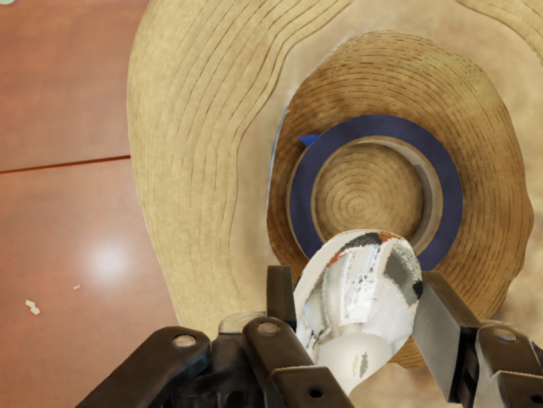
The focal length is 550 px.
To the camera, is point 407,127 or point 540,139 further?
point 407,127

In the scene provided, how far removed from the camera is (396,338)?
174mm

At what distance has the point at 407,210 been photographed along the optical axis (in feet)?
1.19

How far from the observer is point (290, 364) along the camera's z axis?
109 millimetres

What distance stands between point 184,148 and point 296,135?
123 mm

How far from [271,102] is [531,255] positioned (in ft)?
0.52

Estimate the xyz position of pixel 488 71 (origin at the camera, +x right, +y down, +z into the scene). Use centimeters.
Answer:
(11.3, -6.9, 28.7)

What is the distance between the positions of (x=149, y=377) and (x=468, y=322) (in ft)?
0.26

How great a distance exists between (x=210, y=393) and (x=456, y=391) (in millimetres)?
63

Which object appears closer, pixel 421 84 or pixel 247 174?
pixel 247 174

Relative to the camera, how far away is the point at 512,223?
325mm

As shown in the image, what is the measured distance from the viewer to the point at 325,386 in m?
0.10

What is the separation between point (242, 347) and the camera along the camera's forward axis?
125 mm

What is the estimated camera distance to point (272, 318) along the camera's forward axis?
0.418 feet

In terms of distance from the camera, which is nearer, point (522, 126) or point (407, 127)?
point (522, 126)

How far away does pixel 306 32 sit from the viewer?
0.25 m

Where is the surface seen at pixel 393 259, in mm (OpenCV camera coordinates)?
(35, 16, 157)

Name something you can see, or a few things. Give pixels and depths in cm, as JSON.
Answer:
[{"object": "blue tape roll", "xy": [392, 134], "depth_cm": 33.2}]
